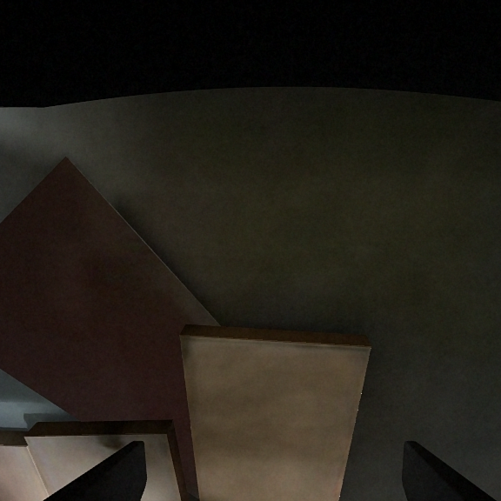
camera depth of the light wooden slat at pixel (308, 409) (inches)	3.1
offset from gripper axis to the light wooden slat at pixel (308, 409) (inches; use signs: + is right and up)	(0.4, 0.4)
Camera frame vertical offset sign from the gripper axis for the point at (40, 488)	down
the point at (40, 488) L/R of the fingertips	left
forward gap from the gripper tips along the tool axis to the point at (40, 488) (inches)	0.8
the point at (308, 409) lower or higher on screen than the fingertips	higher
